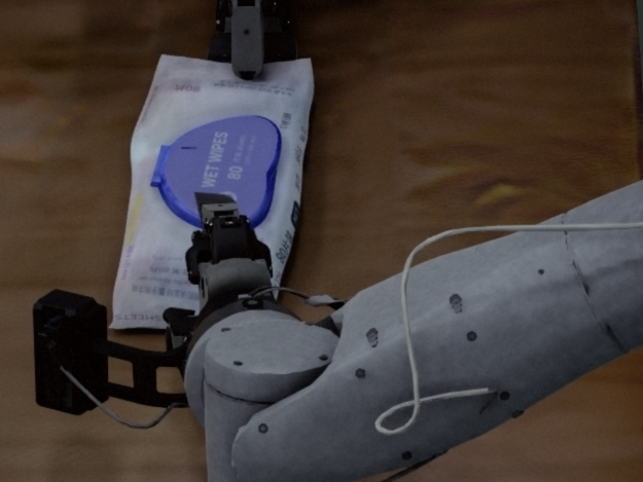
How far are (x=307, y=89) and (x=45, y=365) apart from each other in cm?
36.8

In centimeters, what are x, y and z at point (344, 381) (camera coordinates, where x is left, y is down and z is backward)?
(-1.2, 7.4, -184.6)

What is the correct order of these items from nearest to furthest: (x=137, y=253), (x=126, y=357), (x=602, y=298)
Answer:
1. (x=602, y=298)
2. (x=126, y=357)
3. (x=137, y=253)

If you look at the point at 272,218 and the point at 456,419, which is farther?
the point at 272,218

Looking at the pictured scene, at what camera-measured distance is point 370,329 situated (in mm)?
1852

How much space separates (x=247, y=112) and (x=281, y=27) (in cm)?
9.3

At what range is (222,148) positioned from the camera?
225.6 cm

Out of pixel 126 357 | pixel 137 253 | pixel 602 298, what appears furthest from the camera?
pixel 137 253

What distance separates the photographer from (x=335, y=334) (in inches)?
76.39

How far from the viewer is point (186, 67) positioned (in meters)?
2.343

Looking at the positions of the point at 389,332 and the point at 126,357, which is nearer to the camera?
the point at 389,332

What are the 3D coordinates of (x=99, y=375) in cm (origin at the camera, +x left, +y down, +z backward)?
(12.9, 7.8, -204.0)

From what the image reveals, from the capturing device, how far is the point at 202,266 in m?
2.046

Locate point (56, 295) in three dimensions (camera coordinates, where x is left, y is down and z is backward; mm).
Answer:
(154, 32, -2037)

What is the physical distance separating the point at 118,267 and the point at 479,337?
0.437 meters

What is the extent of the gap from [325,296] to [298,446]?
16.9 centimetres

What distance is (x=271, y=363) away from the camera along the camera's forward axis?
1869 millimetres

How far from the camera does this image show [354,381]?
1.845 metres

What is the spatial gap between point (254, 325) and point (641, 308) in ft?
0.727

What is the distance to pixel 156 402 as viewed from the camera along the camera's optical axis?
201.2 cm

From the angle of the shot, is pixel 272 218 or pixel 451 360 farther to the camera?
pixel 272 218

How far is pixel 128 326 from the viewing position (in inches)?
86.20

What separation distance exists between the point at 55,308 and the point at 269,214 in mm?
238
